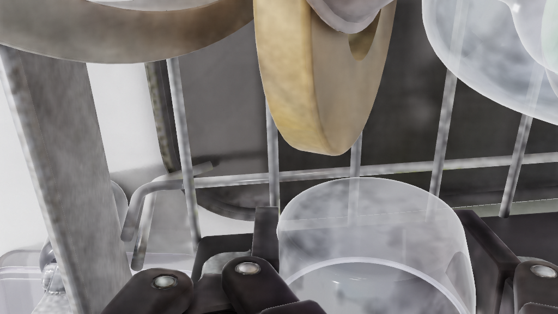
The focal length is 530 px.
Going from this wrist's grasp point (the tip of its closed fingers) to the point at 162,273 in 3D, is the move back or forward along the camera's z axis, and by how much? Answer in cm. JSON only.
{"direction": "back", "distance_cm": 5.4}

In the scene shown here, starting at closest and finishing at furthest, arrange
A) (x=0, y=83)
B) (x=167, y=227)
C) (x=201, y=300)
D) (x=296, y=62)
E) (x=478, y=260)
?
1. (x=296, y=62)
2. (x=201, y=300)
3. (x=478, y=260)
4. (x=0, y=83)
5. (x=167, y=227)

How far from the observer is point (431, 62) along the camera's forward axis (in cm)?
23.0

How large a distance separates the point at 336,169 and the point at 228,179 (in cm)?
3.9

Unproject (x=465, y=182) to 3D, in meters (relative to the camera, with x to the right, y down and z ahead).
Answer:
(0.094, 0.013, 0.264)

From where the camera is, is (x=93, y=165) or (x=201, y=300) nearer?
(x=201, y=300)

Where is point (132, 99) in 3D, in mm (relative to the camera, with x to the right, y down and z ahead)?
(-65, -25, 232)

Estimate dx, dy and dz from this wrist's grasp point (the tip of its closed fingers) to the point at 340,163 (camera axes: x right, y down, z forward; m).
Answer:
(0.004, -0.020, 0.082)

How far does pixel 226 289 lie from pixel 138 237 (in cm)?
9.5

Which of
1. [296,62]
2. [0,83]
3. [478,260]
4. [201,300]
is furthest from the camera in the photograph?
[0,83]

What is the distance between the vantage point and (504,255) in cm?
13.4

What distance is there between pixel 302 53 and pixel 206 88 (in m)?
0.144

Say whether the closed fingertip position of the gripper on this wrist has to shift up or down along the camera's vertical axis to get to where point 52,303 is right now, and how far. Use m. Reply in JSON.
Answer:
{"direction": "down", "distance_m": 0.032}

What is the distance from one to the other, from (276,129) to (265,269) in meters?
0.069

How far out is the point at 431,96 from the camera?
23.8 centimetres

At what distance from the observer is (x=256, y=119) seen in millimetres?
236

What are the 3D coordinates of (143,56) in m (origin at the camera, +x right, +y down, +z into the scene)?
(-0.024, -0.018, 0.094)

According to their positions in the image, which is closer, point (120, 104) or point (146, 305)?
point (146, 305)

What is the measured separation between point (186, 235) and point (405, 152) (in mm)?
118

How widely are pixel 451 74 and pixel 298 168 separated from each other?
0.316 ft

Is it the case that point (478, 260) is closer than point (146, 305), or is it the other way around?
point (146, 305)

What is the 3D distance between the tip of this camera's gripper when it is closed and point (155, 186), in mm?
73

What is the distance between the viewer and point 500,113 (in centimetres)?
24.6

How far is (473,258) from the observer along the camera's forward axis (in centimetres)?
14.5

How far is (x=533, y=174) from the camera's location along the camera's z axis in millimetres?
266

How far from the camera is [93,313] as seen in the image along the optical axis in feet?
0.446

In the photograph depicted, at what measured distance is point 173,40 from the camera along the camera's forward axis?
9.8 cm
